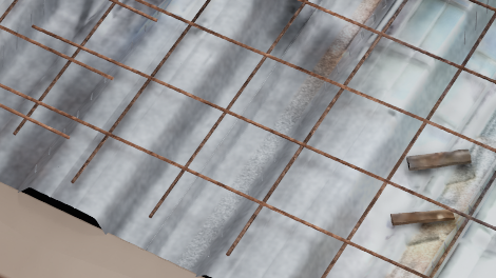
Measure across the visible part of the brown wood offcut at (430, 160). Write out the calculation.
Physical span ≈ 11.1 cm
Opposite edges: (407, 163), (470, 155)
Span in the image = √((470 - 407)² + (163 - 155)²) = 64 px
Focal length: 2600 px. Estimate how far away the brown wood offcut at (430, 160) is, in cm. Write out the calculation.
Depth = focal length · physical span / span in the image = 2600 · 11.1 / 64 = 450.9 cm
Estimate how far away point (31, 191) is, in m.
4.529
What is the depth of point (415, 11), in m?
4.614
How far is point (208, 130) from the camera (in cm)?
450.7
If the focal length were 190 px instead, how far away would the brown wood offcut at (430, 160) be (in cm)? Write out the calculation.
Depth = focal length · physical span / span in the image = 190 · 11.1 / 64 = 33.0 cm
